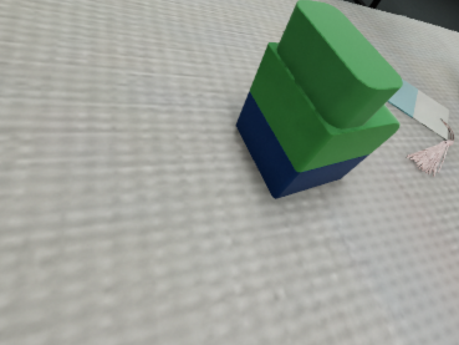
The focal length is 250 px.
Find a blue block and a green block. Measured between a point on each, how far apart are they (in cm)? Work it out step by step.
Blue block: at (275, 181), depth ≈ 15.5 cm
Green block: at (330, 67), depth ≈ 10.5 cm
Difference across the image ≈ 5.1 cm
Depth difference = 15.5 - 10.5 = 5.0 cm
Straight-line distance = √(difference across the image² + depth difference²) = √(5.1² + 5.0²) = 7.1 cm
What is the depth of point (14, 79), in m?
0.148
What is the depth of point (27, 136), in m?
0.133
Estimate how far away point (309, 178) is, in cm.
15.3
